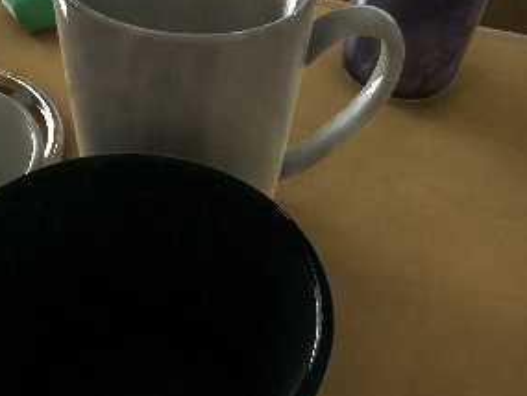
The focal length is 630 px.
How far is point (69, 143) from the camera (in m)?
0.33
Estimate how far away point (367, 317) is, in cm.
26.8
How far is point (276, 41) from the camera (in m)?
0.19
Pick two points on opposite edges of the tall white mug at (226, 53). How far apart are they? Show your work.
Physical span ≈ 12.8 cm
Edges: (55, 15), (393, 90)
Span in pixels = √((393 − 55)² + (90 − 15)²) = 346 px
